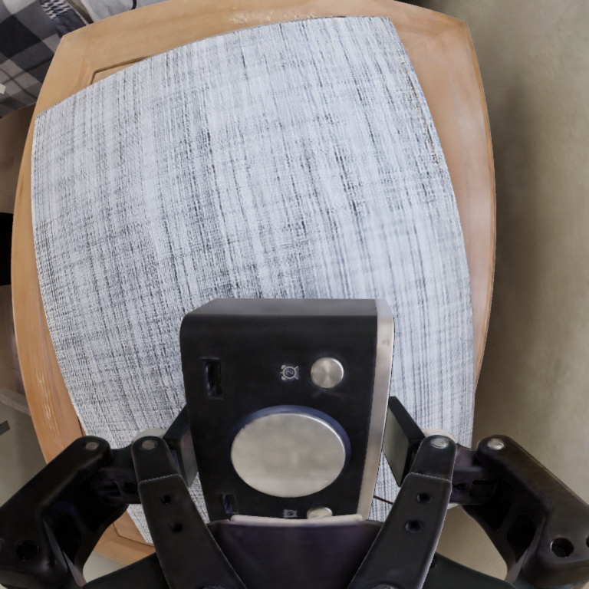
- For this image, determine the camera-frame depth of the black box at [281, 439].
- 8.9 centimeters
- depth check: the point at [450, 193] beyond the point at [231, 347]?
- yes
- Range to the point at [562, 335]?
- 17.6 centimeters
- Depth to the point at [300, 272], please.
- 18.4 centimeters
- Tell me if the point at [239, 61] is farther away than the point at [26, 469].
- no
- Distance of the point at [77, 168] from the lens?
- 17.5 centimeters
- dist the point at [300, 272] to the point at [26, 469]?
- 105.6 centimeters
